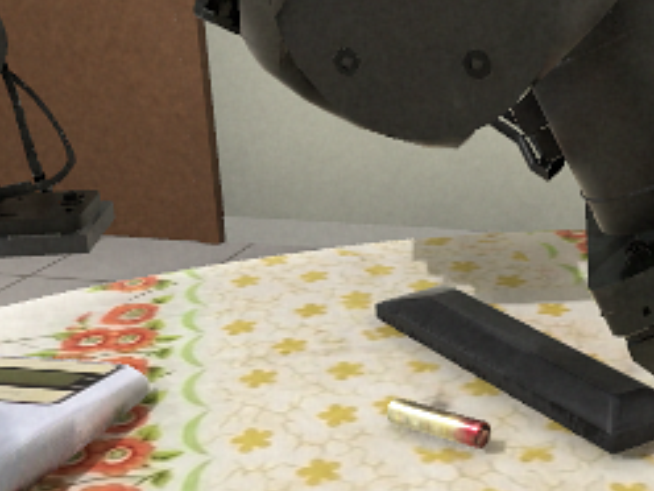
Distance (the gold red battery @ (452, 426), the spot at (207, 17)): 27.9 cm
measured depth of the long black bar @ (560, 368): 43.1 cm
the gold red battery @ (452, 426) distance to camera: 41.2 cm
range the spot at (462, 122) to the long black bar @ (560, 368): 24.1 cm
